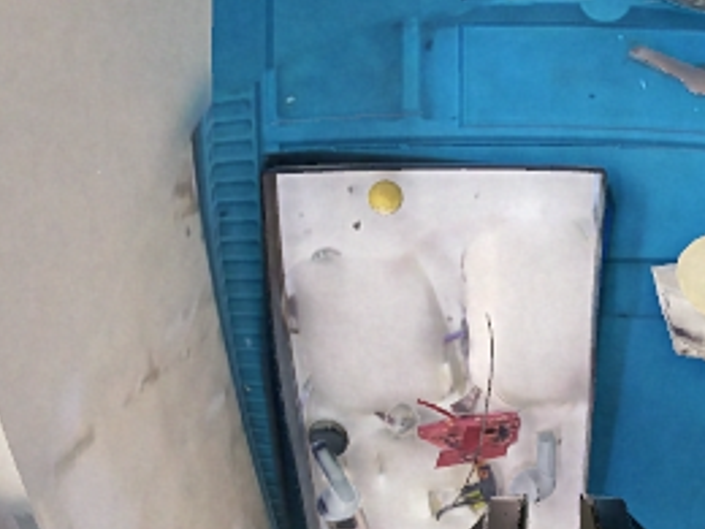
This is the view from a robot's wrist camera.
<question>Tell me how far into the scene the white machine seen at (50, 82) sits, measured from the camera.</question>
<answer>~12.5 centimetres.</answer>
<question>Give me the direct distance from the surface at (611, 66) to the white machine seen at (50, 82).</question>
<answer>~14.5 centimetres.</answer>
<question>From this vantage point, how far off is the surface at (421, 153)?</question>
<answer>~18.1 centimetres.</answer>
